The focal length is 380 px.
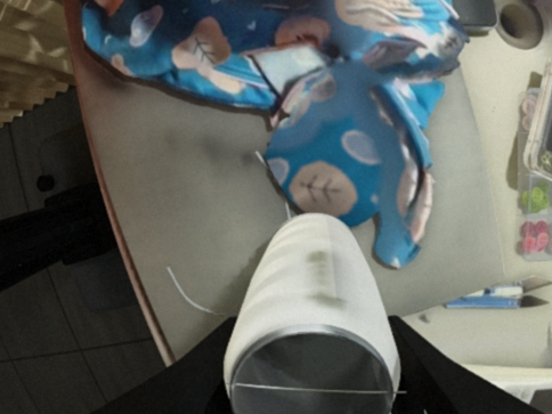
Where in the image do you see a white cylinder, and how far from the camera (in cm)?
(322, 352), 13.9 cm

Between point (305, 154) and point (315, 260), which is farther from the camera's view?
point (305, 154)

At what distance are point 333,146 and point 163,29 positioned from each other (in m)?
0.129

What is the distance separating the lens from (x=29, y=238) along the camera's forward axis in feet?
1.732

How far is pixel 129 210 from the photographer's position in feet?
0.816

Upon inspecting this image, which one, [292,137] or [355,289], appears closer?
[355,289]

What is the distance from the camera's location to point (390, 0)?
199 mm

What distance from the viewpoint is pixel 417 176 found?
0.220m

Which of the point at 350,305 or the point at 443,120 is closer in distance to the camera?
the point at 350,305

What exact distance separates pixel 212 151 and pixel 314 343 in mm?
141

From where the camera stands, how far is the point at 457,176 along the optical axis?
0.228 meters

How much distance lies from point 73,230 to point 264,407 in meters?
0.698

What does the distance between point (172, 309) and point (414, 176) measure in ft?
0.614

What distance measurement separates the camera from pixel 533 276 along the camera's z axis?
24.5 cm

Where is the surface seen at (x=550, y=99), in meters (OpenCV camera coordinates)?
(0.180, -0.077, 0.199)

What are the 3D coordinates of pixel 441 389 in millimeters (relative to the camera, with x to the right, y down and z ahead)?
(31, 34, 60)

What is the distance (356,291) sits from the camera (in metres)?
0.096

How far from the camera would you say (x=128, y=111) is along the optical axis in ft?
0.784
